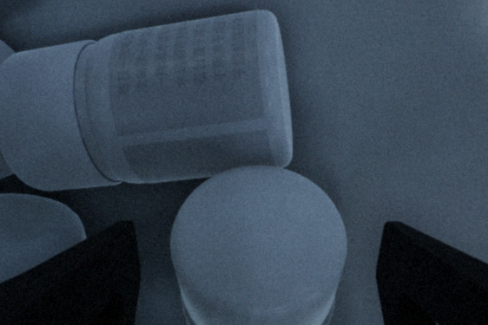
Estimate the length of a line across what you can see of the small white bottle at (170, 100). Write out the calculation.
Actual span ≈ 4.1 cm
Opposite edges: (77, 112), (288, 86)
Apparent span = √((288 - 77)² + (112 - 86)²) = 213 px
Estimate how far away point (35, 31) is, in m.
0.110
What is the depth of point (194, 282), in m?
0.075
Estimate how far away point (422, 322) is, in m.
0.086
